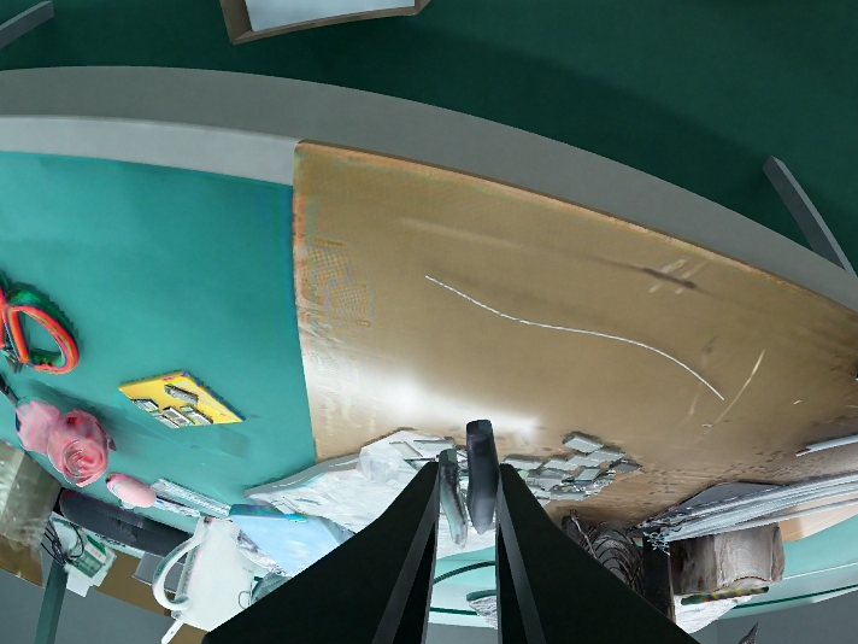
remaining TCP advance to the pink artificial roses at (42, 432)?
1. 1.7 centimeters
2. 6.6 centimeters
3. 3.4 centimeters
2

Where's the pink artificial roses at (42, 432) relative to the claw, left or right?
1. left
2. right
1

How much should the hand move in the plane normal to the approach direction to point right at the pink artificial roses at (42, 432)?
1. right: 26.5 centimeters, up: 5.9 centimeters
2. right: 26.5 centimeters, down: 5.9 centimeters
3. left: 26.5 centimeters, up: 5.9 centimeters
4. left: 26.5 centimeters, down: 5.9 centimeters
4

